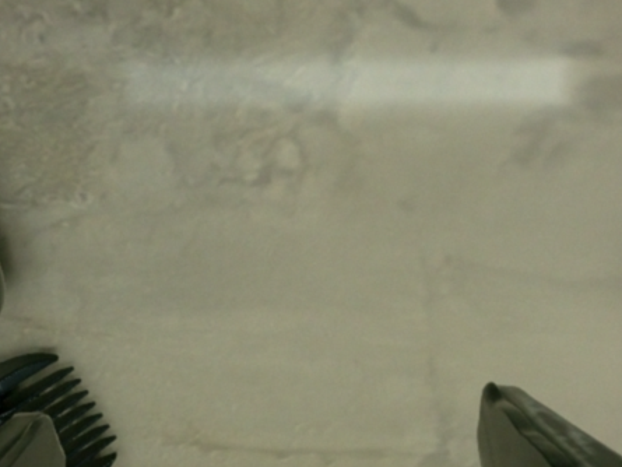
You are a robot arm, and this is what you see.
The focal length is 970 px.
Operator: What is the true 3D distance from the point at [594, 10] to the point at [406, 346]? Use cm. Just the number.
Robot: 11.4
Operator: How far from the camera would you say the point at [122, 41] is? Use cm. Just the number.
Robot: 25.3
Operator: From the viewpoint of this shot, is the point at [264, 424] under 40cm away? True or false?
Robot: true
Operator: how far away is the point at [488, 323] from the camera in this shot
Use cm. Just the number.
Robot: 30.1
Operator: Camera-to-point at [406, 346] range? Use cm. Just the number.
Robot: 30.3
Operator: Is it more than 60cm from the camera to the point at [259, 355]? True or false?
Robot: false
